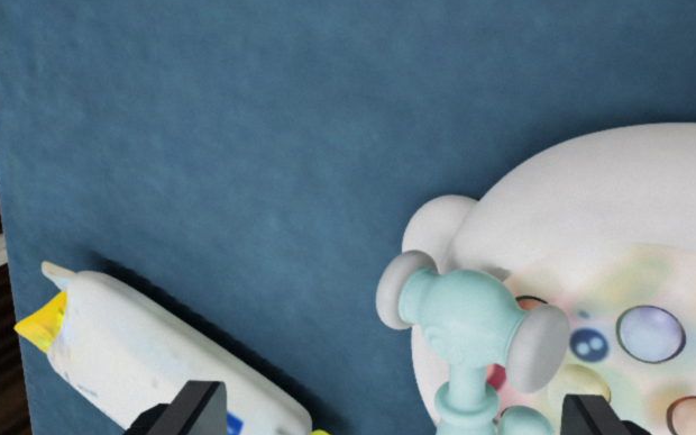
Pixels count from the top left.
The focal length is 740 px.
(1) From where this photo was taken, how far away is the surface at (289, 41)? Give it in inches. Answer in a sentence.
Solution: The camera sees the surface at (289, 41) at a depth of 14.2 inches.
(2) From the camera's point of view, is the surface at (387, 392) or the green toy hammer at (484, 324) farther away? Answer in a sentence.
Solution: Measured from the camera, the farther of the green toy hammer at (484, 324) and the surface at (387, 392) is the surface at (387, 392).
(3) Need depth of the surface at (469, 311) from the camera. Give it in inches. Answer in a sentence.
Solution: The camera is separated from the surface at (469, 311) by 10.5 inches.
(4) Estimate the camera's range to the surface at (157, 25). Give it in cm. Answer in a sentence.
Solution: The z-distance from the camera to the surface at (157, 25) is 40.0 centimeters.
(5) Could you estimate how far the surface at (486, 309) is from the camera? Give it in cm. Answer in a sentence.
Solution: In camera coordinates, the surface at (486, 309) has a depth of 26.6 centimeters.
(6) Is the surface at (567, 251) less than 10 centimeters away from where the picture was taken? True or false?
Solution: False
